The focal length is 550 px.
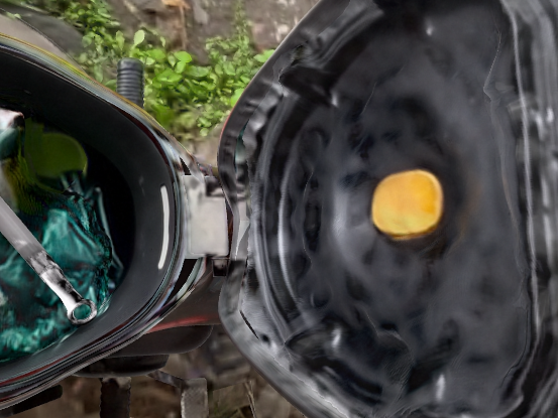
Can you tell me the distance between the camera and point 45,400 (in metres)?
0.553

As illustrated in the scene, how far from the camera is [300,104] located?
0.373 meters

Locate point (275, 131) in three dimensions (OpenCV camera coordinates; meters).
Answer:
(-0.002, -0.055, 0.392)

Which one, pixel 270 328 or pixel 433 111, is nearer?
pixel 433 111

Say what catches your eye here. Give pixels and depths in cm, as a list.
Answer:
- silver metal rod (0, 213): 36.9 cm

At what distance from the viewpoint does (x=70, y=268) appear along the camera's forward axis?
1.434ft

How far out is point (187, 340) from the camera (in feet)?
2.163

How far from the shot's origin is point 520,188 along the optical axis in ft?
0.768

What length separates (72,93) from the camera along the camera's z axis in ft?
1.309

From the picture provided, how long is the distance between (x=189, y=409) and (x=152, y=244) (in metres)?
0.400

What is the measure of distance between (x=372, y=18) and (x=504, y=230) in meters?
0.143

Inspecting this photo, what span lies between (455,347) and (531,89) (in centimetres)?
12.8

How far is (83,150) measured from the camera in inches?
19.53

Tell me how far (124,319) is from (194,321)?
0.753ft

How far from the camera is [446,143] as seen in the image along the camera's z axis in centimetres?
29.4

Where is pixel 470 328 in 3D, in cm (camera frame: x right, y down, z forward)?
(9.3, 5.8, 26.8)

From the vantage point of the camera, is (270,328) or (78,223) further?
(78,223)

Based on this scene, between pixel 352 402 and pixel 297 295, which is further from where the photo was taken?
pixel 297 295
